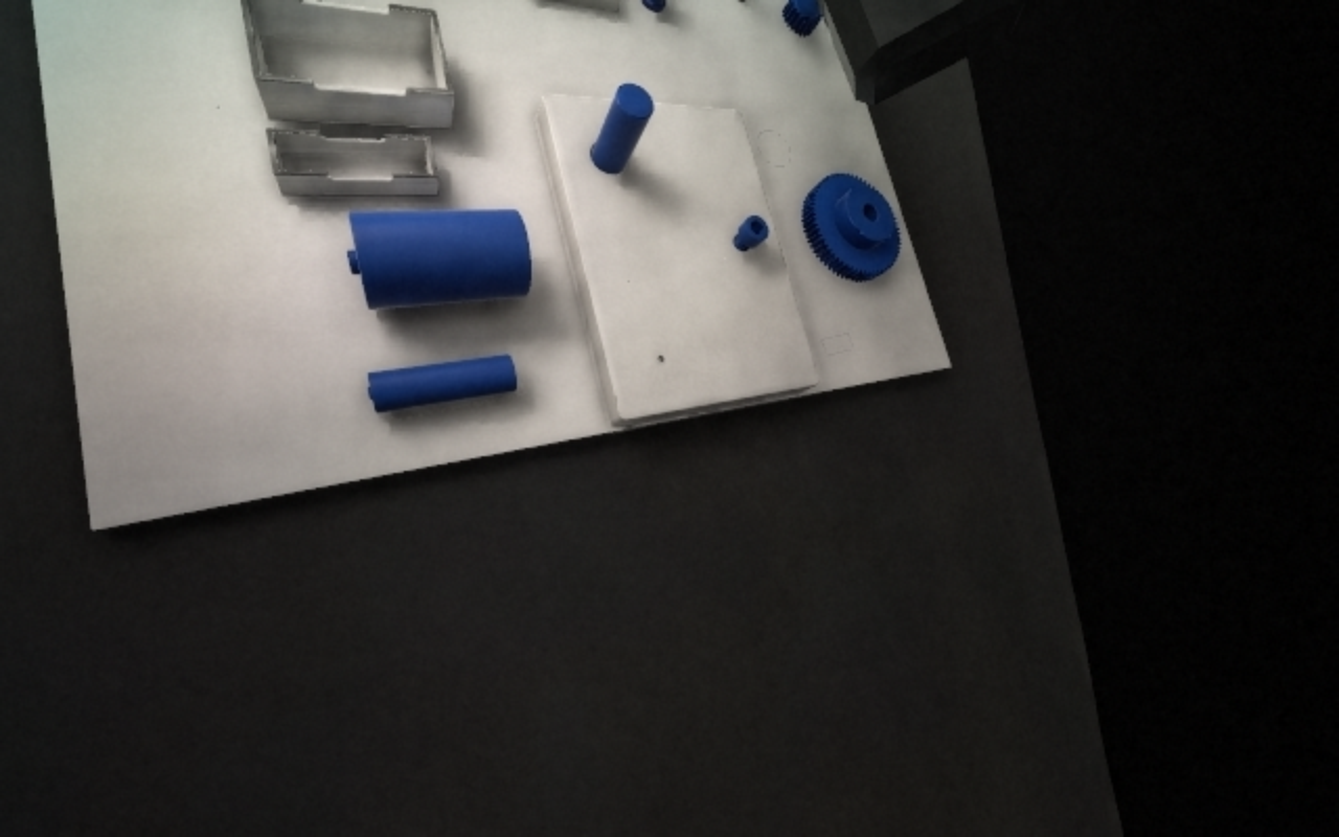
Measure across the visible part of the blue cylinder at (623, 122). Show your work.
Physical size: about 3.8 cm
Endpoints: (600, 170), (641, 88)
Size in the image = sqrt((641 - 600)^2 + (170 - 88)^2) = 92 px
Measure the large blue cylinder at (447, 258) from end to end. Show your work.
Physical size: about 6.1 cm
Endpoints: (349, 260), (530, 257)
Size in the image = sqrt((530 - 349)^2 + (260 - 257)^2) = 181 px
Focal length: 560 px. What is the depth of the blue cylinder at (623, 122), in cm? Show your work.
Distance from the camera = focal length * physical size / size in the image = 560 * 3.8 / 92 = 23.1 cm
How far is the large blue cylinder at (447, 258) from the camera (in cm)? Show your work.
Distance from the camera = focal length * physical size / size in the image = 560 * 6.1 / 181 = 18.9 cm
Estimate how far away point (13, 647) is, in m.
0.159
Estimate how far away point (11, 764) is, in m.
0.154
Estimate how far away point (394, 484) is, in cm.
20.7
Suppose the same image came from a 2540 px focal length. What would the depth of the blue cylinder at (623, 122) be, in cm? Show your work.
Distance from the camera = focal length * physical size / size in the image = 2540 * 3.8 / 92 = 104.9 cm
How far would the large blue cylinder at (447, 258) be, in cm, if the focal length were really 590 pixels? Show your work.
Distance from the camera = focal length * physical size / size in the image = 590 * 6.1 / 181 = 19.9 cm
